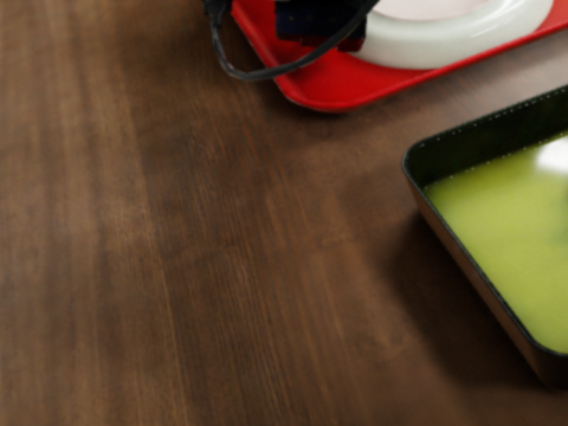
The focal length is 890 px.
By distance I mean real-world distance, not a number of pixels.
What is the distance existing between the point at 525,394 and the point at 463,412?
0.113 ft

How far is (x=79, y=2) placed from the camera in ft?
2.858

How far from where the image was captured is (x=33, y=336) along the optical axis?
1.885 feet

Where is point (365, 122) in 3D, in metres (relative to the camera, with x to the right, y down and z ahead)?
(0.059, -0.067, 0.668)

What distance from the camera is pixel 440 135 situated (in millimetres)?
579

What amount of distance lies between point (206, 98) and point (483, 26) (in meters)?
0.220

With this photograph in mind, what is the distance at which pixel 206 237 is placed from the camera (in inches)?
24.10

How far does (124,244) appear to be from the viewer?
0.621 metres

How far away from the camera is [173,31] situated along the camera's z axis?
0.803m

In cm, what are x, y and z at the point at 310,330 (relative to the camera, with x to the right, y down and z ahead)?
(1.6, 7.1, 54.2)

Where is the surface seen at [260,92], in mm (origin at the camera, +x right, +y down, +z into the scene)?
(-19, -96, 716)

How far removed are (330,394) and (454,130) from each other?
19.0 cm

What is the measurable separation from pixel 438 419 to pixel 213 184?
249mm

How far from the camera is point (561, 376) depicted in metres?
0.469

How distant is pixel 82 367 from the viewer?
1.804 feet

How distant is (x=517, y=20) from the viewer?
0.691 meters

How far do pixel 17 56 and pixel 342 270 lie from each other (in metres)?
0.426

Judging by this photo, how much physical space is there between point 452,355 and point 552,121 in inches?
7.20
